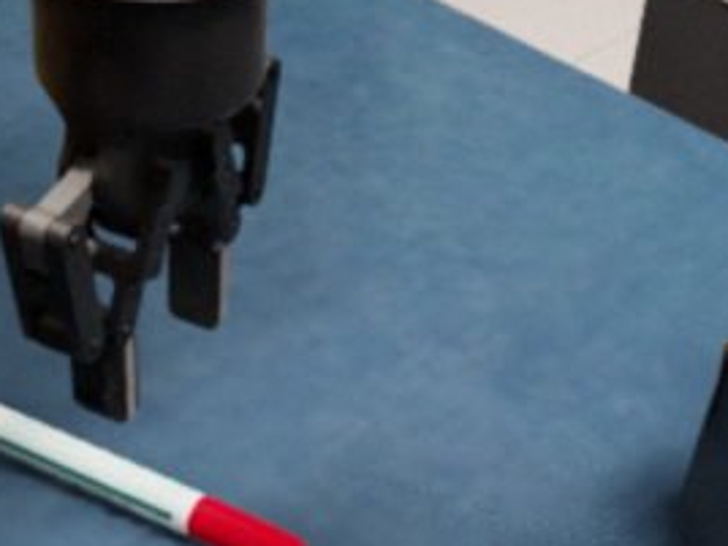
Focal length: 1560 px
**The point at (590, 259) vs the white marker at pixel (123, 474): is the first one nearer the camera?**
no

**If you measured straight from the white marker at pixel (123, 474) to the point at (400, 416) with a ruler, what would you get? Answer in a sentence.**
Between the white marker at pixel (123, 474) and the point at (400, 416), the distance is 5.1 inches.

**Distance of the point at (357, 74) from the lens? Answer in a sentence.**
The point at (357, 74) is at a depth of 36.3 inches.

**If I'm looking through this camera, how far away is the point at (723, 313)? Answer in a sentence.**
Looking through the camera, the point at (723, 313) is about 29.9 inches away.

